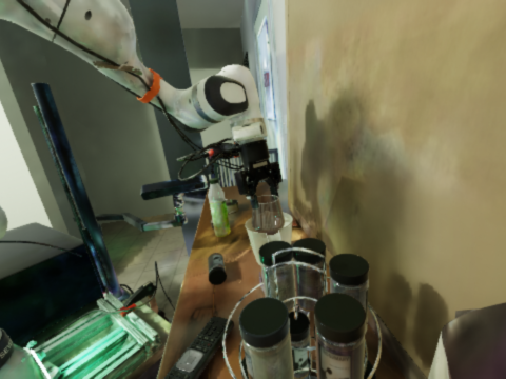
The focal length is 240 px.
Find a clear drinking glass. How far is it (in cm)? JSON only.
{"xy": [266, 218], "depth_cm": 61.9}
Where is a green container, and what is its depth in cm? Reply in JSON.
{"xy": [220, 204], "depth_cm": 82.9}
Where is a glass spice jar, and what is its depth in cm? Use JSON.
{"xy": [270, 366], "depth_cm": 20.3}
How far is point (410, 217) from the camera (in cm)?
33.0
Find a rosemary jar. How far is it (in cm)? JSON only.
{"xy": [328, 366], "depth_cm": 20.9}
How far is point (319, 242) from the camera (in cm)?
32.3
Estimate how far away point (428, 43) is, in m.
0.278
